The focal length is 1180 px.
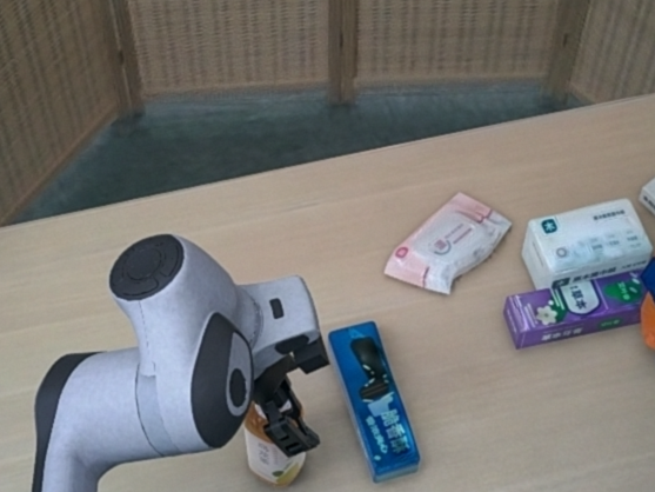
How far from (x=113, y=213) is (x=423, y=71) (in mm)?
1211

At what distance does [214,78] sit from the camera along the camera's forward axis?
2641 mm

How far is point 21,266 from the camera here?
1602 millimetres

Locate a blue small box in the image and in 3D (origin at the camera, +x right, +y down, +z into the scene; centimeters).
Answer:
(393, 443), at (7.8, 23.4, 140.7)

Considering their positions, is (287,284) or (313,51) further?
(313,51)

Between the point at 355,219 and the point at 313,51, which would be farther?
the point at 313,51

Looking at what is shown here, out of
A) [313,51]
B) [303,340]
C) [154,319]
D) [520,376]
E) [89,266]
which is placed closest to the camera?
[154,319]

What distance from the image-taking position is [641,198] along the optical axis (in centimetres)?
165.8

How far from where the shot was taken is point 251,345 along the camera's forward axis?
106.2 cm

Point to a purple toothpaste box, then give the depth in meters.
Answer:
(627, 296), 1.524 meters

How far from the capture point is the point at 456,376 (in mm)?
1504

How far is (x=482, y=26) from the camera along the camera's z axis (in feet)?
8.44

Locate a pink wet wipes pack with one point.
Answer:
(428, 257)

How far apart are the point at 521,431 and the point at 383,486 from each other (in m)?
0.19

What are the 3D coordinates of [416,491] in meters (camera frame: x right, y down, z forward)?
(0.107, 0.293, 1.414)

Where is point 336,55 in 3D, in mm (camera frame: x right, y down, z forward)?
(21, -427, 2642)

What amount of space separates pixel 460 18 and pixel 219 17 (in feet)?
1.72

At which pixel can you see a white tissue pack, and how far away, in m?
(620, 240), 1.528 m

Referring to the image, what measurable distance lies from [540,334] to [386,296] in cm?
21.1

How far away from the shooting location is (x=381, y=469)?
1.39 m

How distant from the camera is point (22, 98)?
2.33m
